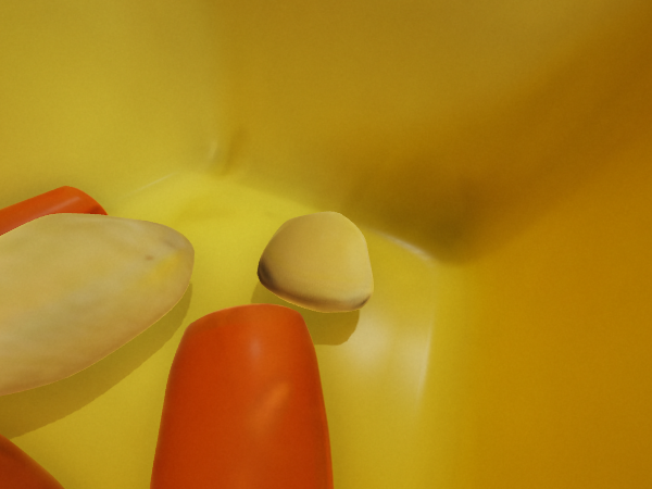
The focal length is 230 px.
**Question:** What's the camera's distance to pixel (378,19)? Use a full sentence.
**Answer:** From the lens, pixel (378,19) is about 8.7 cm away.

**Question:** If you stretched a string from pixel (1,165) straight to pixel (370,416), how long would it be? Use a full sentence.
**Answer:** From pixel (1,165) to pixel (370,416) it is 15.7 cm.

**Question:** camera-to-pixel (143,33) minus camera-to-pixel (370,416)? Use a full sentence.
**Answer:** The depth of pixel (143,33) minus the depth of pixel (370,416) comes out to 3.9 cm.

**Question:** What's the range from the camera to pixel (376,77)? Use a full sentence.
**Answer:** The range from the camera to pixel (376,77) is 9.7 cm.

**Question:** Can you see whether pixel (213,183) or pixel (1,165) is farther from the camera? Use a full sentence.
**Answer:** Between pixel (213,183) and pixel (1,165), the greater distance from the camera belongs to pixel (213,183).

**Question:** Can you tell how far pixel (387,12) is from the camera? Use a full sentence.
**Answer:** In camera coordinates, pixel (387,12) has a depth of 8.5 cm.

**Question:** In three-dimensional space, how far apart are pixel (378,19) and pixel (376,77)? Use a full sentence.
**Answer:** Measured point to point, pixel (378,19) and pixel (376,77) are 1.8 cm apart.

